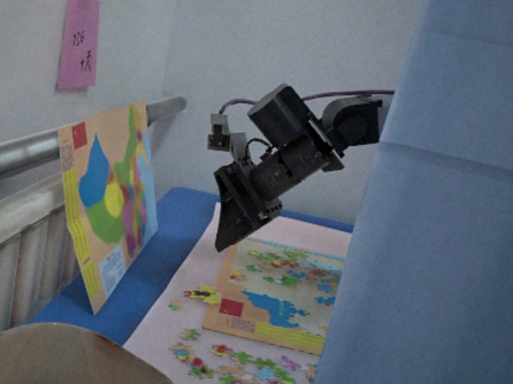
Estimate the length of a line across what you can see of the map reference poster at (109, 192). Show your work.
Physical size ~ 26.5 cm
Edges: (101, 111), (118, 283)
Size in the image = sqrt((118 - 101)**2 + (283 - 111)**2) = 173 px
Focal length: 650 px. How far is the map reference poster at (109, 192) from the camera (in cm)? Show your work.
Distance from the camera = focal length * physical size / size in the image = 650 * 26.5 / 173 = 99.6 cm
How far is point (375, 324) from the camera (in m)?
0.38
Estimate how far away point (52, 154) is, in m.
0.82
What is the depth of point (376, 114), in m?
0.88
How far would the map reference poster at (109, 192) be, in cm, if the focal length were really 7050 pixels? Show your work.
Distance from the camera = focal length * physical size / size in the image = 7050 * 26.5 / 173 = 1079.9 cm
